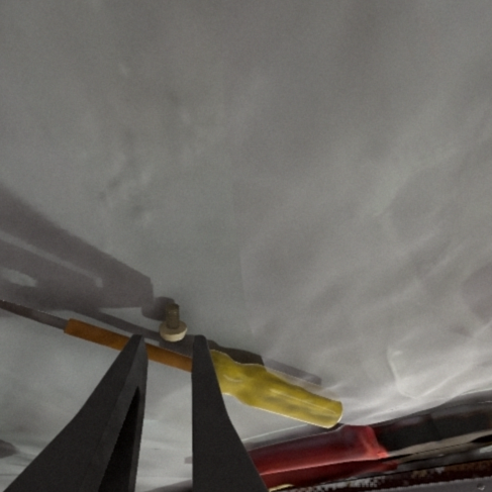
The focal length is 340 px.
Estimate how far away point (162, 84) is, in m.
0.071
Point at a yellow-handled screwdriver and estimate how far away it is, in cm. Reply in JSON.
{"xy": [285, 394], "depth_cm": 14.0}
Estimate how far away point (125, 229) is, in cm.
9.8
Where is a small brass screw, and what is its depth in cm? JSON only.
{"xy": [173, 325], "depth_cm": 12.0}
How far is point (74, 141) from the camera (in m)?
0.079
